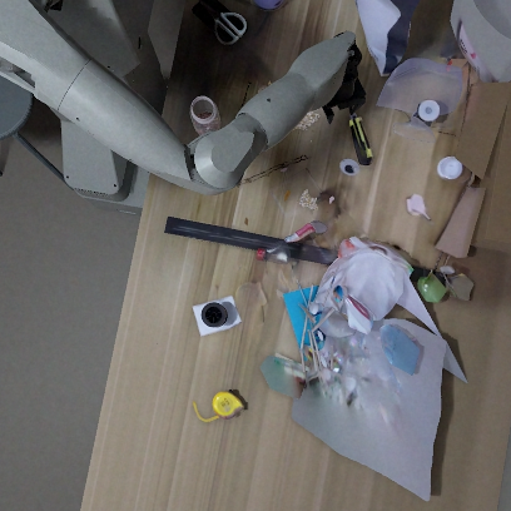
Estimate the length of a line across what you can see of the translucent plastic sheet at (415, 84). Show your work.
Physical span ≈ 20.9 cm
Edges: (388, 79), (460, 94)
Apparent span = √((460 − 388)² + (94 − 79)²) = 74 px
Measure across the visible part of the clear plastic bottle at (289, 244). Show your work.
Physical span ≈ 17.3 cm
Edges: (270, 261), (319, 220)
Apparent span = √((319 − 270)² + (261 − 220)²) = 64 px
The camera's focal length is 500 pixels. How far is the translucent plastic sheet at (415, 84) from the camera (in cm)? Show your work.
Depth = focal length × physical span ÷ apparent span = 500 × 20.9 ÷ 74 = 141.2 cm
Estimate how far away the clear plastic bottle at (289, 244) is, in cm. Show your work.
Depth = focal length × physical span ÷ apparent span = 500 × 17.3 ÷ 64 = 135.2 cm
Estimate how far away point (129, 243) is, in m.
2.177
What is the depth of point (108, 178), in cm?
181.1
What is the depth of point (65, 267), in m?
2.180
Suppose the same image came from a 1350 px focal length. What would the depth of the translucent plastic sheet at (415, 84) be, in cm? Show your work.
Depth = focal length × physical span ÷ apparent span = 1350 × 20.9 ÷ 74 = 381.3 cm
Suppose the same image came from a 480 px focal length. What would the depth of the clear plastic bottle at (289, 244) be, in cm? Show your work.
Depth = focal length × physical span ÷ apparent span = 480 × 17.3 ÷ 64 = 129.8 cm
